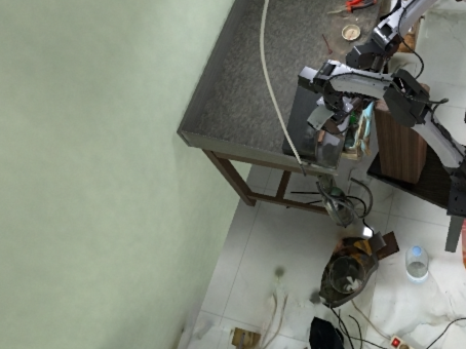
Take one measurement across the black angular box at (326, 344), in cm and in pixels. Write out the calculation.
Real size ≈ 13.6 cm
Edges: (309, 342), (343, 346)
Size in pixels = √((343 - 309)² + (346 - 342)²) = 34 px
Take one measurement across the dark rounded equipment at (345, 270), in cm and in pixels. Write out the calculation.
Real size ≈ 36.5 cm
Edges: (320, 298), (380, 233)
Size in pixels = √((380 - 320)² + (298 - 233)²) = 88 px
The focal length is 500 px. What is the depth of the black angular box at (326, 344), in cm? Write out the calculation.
Distance from the camera = focal length · real size / size in pixels = 500 · 13.6 / 34 = 200.0 cm
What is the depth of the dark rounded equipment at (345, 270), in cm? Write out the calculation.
Distance from the camera = focal length · real size / size in pixels = 500 · 36.5 / 88 = 207.4 cm
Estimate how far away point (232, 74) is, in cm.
188.7
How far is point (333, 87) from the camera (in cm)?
136.3
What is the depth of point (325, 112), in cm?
150.5
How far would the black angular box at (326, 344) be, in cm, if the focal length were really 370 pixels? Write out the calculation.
Distance from the camera = focal length · real size / size in pixels = 370 · 13.6 / 34 = 148.0 cm
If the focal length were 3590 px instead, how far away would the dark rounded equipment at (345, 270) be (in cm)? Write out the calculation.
Distance from the camera = focal length · real size / size in pixels = 3590 · 36.5 / 88 = 1489.0 cm
